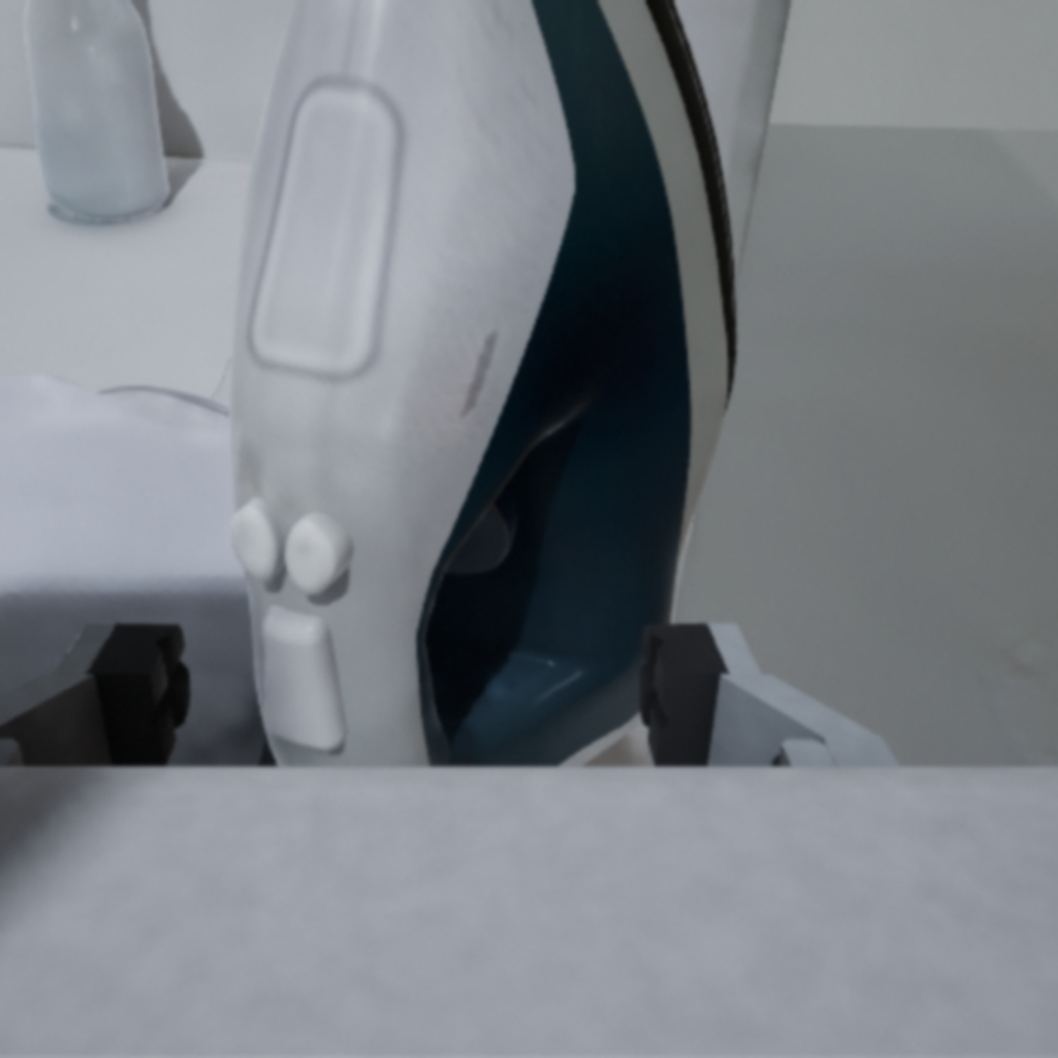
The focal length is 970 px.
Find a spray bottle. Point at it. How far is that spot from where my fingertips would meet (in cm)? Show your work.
Where the fingertips would meet: at (414, 654), depth ~ 16.5 cm
Spray bottle: at (89, 109), depth ~ 53.3 cm
Ahead = object depth - fingertip depth = 53.3 - 16.5 = 36.8 cm
Right of the fingertips ~ -19.6 cm
Down from the fingertips ~ -25.1 cm
Distance = sqrt(ahead**2 + right**2 + down**2) = sqrt(36.8**2 + (-19.6)**2 + (-25.1)**2) = 48.7 cm
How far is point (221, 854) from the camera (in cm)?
9.9
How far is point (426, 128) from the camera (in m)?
0.134
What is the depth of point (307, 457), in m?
0.140
